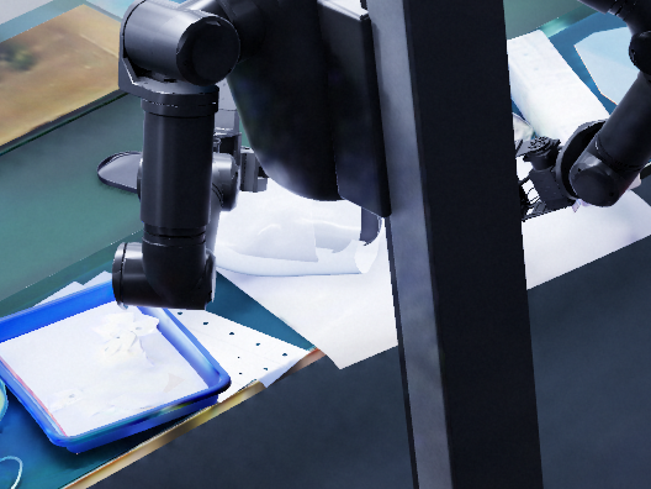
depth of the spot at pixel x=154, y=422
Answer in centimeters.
403 cm.

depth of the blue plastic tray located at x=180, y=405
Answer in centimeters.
402 cm.

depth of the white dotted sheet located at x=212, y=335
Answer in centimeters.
421 cm.

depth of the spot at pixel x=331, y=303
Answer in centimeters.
425 cm.

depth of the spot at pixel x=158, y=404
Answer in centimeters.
403 cm.

